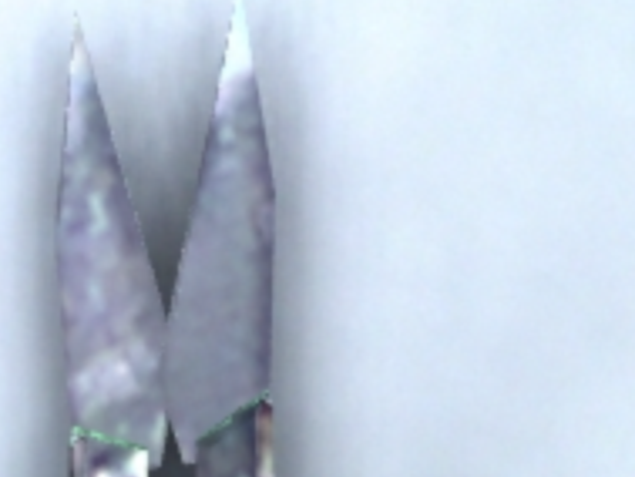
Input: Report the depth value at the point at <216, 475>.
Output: approximately 11.6 cm
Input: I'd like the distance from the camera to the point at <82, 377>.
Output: approximately 11.7 cm
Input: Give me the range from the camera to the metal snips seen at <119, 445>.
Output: approximately 11.6 cm
